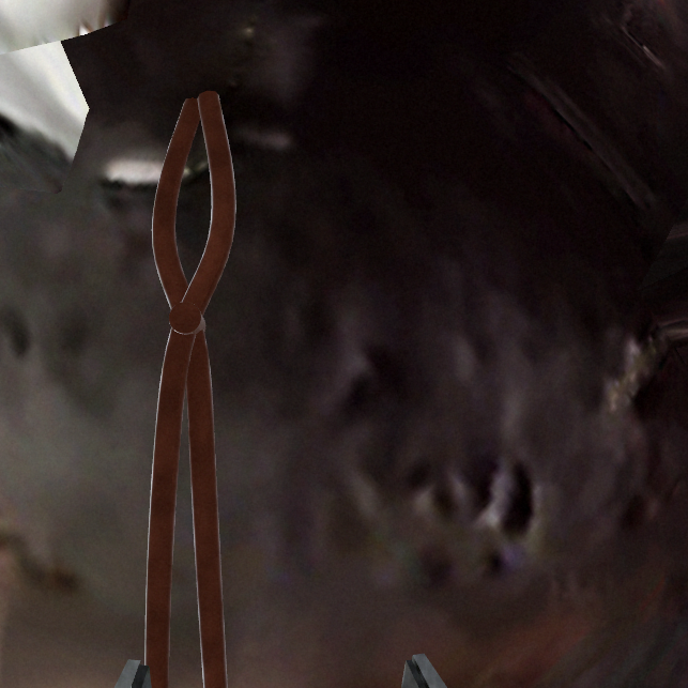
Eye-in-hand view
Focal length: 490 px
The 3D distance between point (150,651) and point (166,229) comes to 19.5 cm.
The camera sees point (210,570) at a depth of 19.4 cm.
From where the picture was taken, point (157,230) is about 21.2 cm away.
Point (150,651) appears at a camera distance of 17.7 cm.
